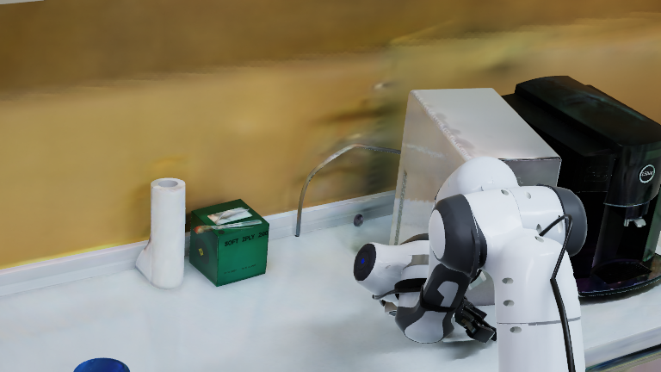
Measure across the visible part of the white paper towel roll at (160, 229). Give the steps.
True size: about 21.9 cm
Edges: (158, 288), (162, 178)
Apparent size = sqrt((162 - 158)^2 + (288 - 178)^2) = 110 px
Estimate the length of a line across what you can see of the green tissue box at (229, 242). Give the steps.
True size: about 16.8 cm
Edges: (229, 201), (229, 283)
Apparent size = 283 - 201 = 82 px
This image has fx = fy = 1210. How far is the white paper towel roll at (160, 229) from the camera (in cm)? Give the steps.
Distance = focal length * true size / apparent size = 1210 * 21.9 / 110 = 240.9 cm
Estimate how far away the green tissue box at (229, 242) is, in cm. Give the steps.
Distance = focal length * true size / apparent size = 1210 * 16.8 / 82 = 247.9 cm
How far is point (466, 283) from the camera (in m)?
1.86
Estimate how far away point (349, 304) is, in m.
2.36
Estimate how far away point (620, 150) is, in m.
2.35
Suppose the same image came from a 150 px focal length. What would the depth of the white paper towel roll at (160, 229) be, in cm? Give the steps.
Distance = focal length * true size / apparent size = 150 * 21.9 / 110 = 29.9 cm
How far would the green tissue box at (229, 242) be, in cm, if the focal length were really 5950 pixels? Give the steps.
Distance = focal length * true size / apparent size = 5950 * 16.8 / 82 = 1219.0 cm
